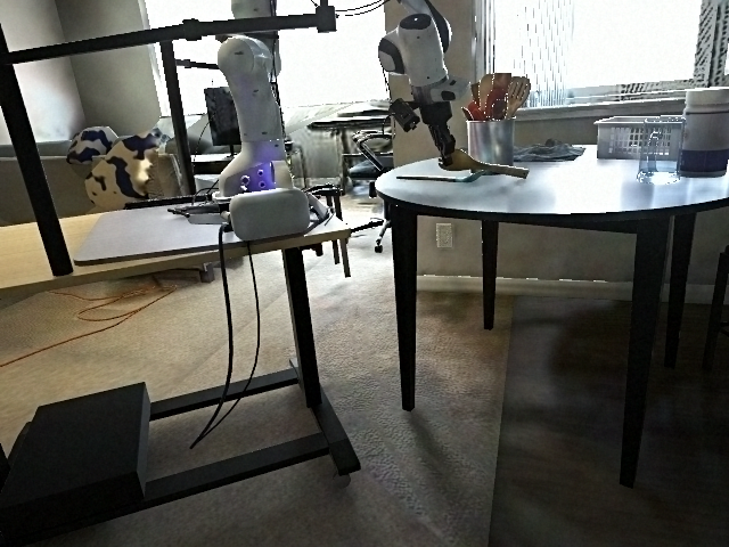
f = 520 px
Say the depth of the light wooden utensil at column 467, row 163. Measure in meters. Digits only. 1.35
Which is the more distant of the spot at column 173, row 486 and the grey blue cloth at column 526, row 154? grey blue cloth at column 526, row 154
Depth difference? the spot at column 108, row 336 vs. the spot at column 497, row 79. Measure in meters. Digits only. 0.93
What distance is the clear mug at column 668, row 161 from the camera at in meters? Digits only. 1.24
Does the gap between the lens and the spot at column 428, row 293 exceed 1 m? Yes.
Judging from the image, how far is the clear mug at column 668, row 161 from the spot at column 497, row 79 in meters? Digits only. 0.57
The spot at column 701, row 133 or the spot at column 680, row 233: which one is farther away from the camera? spot at column 680, row 233
